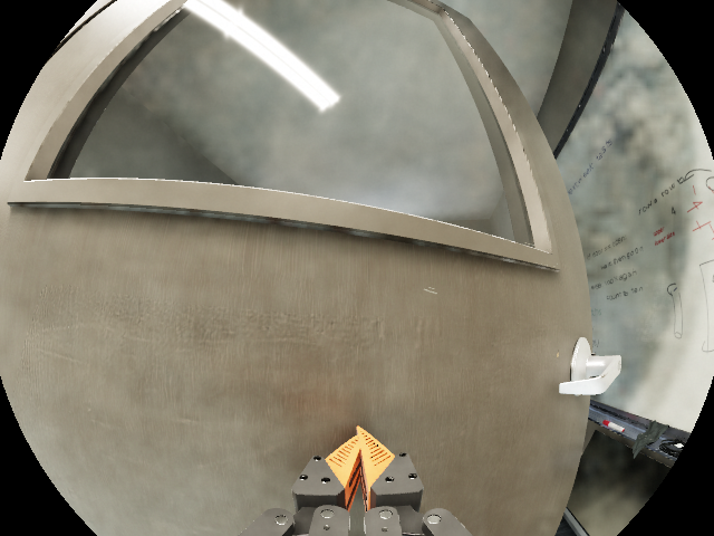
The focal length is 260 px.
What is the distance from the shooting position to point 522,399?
202mm

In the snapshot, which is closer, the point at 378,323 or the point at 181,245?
the point at 181,245

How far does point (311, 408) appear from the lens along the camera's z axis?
0.136m

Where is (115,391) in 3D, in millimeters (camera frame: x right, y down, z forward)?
(-144, 74, 92)

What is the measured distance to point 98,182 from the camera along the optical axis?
10.4 centimetres

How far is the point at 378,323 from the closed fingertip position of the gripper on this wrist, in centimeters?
8.3

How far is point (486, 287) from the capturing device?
0.210 meters

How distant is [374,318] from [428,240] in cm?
7.1

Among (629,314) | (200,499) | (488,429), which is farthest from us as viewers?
(629,314)

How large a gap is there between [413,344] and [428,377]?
0.029m

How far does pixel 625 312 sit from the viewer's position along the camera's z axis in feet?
1.791

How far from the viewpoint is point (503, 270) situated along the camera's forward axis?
224 millimetres

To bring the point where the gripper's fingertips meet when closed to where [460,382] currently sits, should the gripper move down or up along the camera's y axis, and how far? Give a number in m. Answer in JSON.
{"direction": "up", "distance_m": 0.022}

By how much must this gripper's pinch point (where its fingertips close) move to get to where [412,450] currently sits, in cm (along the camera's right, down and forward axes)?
(3.9, 2.0, 1.8)

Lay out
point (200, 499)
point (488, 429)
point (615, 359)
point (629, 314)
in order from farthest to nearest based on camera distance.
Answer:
1. point (629, 314)
2. point (615, 359)
3. point (488, 429)
4. point (200, 499)

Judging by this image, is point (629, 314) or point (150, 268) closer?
point (150, 268)

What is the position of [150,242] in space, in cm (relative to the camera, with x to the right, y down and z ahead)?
(-12.7, -1.5, 12.1)

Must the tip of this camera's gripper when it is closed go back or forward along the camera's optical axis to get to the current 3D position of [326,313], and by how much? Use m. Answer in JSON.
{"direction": "forward", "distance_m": 0.021}

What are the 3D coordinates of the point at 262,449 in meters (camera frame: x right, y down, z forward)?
(-0.056, 0.107, 0.119)

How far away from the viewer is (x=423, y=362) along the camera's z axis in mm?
170

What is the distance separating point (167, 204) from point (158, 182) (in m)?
0.019

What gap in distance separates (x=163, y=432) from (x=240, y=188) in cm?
15.8

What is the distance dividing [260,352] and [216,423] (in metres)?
0.053

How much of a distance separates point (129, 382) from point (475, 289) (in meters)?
0.262

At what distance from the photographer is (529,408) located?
0.669 ft

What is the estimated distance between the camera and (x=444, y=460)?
0.157 m
